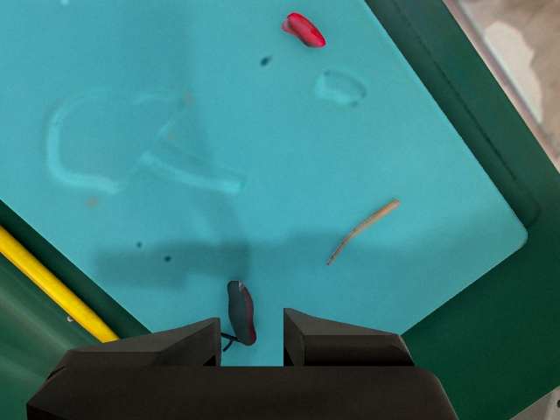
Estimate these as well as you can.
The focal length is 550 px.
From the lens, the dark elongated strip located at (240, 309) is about 7.9 inches away.
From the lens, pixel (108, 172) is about 7.2 inches away.
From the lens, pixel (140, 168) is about 7.2 inches away.
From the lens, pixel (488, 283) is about 8.7 inches away.
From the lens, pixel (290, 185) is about 7.5 inches away.
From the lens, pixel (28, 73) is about 6.7 inches away.
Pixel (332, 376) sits 3.7 inches from the camera.
